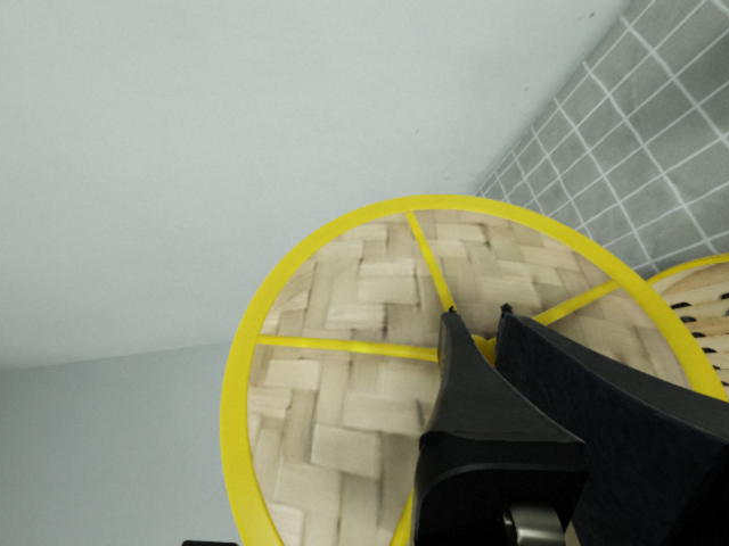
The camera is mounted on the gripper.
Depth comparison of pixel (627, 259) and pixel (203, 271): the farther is pixel (203, 271).
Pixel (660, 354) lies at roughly 14.6 centimeters from the camera.
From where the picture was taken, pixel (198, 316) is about 101.0 centimeters away.
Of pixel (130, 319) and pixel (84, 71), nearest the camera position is pixel (84, 71).
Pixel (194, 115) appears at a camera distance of 35.4 centimeters.
